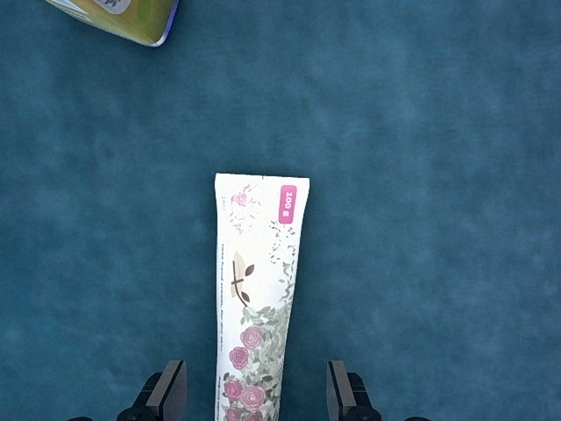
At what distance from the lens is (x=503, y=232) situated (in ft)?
0.843

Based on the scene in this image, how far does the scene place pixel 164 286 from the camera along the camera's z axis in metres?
0.263

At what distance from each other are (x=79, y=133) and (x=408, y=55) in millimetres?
192

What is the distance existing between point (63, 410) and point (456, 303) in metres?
0.255

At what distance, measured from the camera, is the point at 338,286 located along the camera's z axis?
262 mm

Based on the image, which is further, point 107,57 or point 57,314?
point 57,314

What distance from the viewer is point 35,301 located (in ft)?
0.869

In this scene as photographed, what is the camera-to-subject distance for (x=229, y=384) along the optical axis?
9.33 inches

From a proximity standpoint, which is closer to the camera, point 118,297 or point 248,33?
point 248,33

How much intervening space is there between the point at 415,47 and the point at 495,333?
0.583 ft

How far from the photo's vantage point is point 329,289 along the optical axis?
26.3 centimetres

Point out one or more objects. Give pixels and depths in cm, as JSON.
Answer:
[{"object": "white tube", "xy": [244, 212], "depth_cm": 23.9}]

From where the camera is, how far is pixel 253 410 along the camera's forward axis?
0.777ft

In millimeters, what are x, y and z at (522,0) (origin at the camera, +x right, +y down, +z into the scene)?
(133, -115, 237)

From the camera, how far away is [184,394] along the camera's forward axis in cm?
19.4

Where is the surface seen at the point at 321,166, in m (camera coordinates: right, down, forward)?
(0.024, -0.026, 0.252)

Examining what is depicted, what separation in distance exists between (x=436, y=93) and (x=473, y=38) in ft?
0.115
